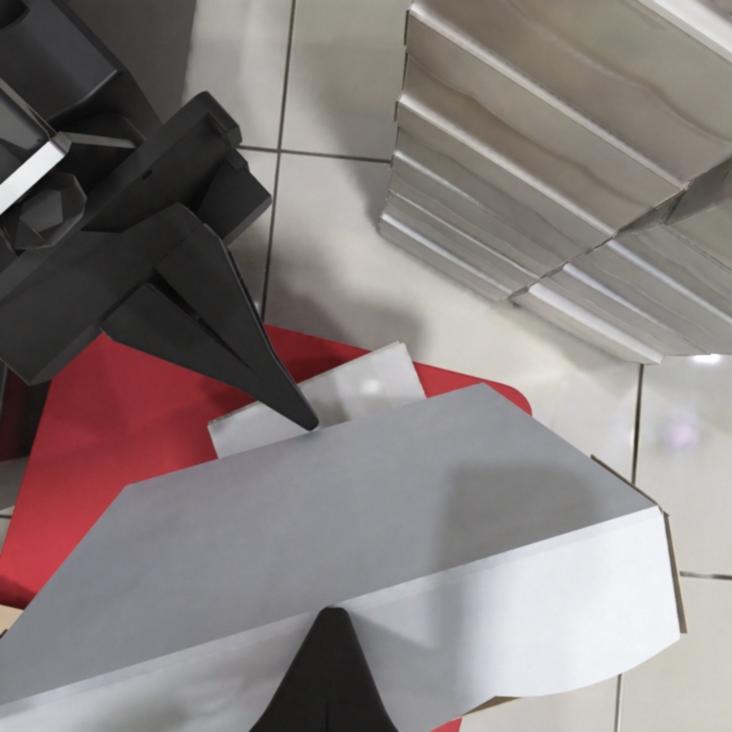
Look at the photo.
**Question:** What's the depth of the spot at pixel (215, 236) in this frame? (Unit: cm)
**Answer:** Roughly 16.8 cm.

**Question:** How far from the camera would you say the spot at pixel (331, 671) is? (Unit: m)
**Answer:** About 0.077 m.

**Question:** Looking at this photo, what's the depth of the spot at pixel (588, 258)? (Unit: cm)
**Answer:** The spot at pixel (588, 258) sits about 39.9 cm away.

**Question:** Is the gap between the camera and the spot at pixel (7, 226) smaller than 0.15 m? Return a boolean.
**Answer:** True

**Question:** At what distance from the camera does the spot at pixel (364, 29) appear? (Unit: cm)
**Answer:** That's 58.7 cm.

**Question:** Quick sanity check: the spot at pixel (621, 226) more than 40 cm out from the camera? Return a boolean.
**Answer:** False

